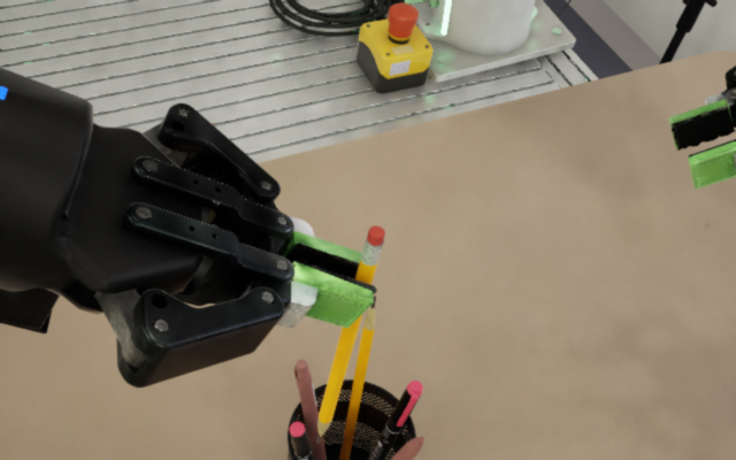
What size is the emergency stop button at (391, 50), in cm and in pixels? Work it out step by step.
True span ≈ 10.0 cm
Opposite edges: (357, 64), (425, 38)
Span in pixels = √((425 − 357)² + (64 − 38)²) = 73 px
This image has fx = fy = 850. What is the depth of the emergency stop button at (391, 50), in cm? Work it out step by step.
Distance = focal length × true span ÷ span in pixels = 850 × 10.0 ÷ 73 = 116.4 cm
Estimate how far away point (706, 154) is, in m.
0.523
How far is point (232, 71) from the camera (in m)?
1.112
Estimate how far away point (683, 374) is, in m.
0.724
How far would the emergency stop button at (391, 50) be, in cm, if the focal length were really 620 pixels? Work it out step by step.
Distance = focal length × true span ÷ span in pixels = 620 × 10.0 ÷ 73 = 84.9 cm
